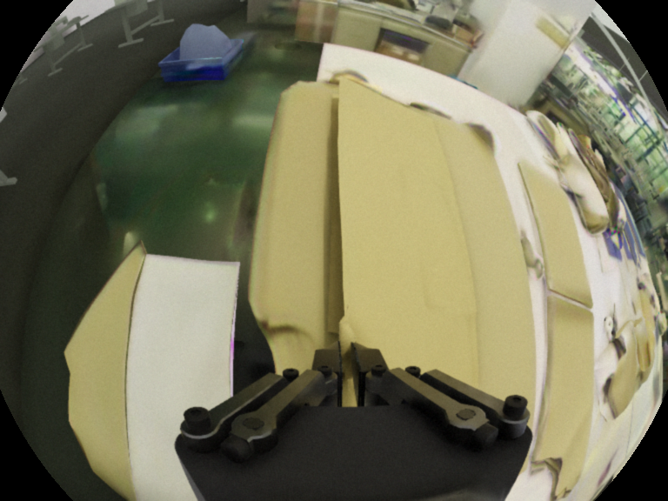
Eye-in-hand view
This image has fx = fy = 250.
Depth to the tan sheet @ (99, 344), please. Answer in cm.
25.0 cm

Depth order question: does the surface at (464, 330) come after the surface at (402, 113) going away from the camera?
no

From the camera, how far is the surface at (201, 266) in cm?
33.0 cm

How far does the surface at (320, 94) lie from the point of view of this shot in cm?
36.7 cm

